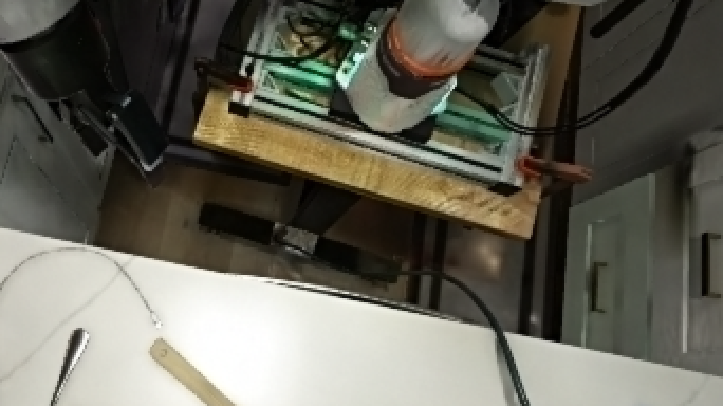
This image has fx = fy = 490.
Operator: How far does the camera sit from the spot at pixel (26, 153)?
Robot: roughly 733 millimetres
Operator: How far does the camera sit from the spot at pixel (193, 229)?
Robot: roughly 1476 millimetres
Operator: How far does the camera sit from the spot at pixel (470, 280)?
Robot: roughly 1724 millimetres
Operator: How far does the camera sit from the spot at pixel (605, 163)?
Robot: roughly 1703 millimetres
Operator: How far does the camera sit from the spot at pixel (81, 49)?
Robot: roughly 327 millimetres
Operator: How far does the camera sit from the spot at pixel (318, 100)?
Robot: roughly 926 millimetres
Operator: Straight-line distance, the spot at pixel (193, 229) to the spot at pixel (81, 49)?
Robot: roughly 1219 millimetres
